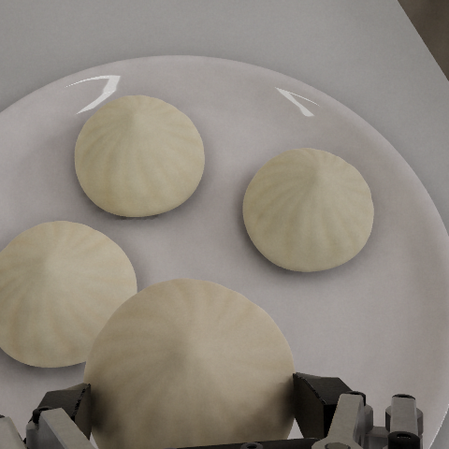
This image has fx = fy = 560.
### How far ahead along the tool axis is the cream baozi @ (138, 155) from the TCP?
4 in

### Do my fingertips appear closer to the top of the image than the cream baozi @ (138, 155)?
No

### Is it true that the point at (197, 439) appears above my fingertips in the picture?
No

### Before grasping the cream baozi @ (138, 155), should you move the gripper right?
No

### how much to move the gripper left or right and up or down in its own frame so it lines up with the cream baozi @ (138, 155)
1 in to the left and 4 in up

